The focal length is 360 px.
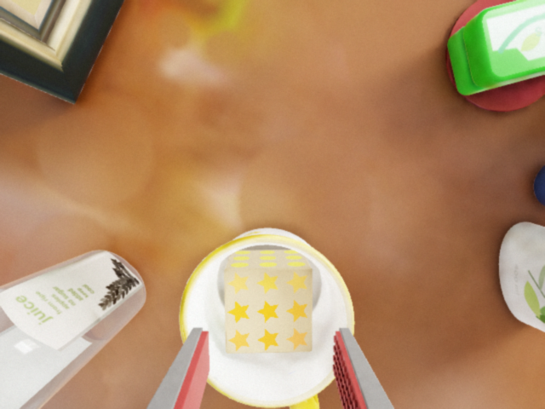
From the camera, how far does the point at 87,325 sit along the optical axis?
200 mm

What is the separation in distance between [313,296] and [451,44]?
22.4cm

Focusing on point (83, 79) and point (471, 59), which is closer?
point (471, 59)

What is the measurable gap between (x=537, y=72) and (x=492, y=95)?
0.040 metres

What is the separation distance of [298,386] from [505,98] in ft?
0.879

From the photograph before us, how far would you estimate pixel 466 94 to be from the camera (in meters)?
0.280

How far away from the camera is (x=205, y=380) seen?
165 mm

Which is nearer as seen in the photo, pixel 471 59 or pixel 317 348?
pixel 317 348

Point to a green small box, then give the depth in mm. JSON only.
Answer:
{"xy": [458, 68], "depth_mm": 274}

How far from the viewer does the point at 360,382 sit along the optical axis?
0.441 feet

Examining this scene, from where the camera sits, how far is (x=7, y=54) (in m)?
0.219

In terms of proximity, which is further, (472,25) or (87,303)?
(472,25)

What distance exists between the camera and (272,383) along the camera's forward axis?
22.4 cm

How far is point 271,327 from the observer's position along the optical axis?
228 millimetres

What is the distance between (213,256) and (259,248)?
8.7 centimetres

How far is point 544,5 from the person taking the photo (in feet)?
0.790

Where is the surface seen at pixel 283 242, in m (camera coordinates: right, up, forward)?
(0.006, -0.022, 0.205)

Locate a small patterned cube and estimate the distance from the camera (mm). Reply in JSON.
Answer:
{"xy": [251, 291], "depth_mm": 226}

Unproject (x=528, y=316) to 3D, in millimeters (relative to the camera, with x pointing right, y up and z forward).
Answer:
(195, -85, 273)
